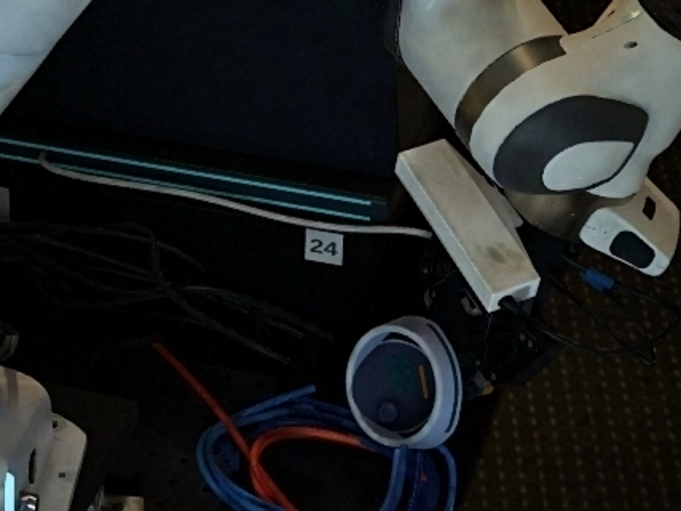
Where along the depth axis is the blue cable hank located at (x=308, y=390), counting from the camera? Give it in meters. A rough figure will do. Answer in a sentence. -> That's 1.7 meters.
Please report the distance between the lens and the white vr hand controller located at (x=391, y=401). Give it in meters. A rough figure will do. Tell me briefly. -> Maybe 1.7 meters.
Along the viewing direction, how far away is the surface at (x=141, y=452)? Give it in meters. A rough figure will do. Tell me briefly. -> About 1.7 meters.
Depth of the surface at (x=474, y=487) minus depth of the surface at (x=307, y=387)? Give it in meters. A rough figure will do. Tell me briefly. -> 1.0 meters farther.
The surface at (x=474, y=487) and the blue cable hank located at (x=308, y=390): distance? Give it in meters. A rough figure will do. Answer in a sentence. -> It's about 1.0 meters.
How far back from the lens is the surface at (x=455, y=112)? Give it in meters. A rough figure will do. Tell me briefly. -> 1.5 meters.
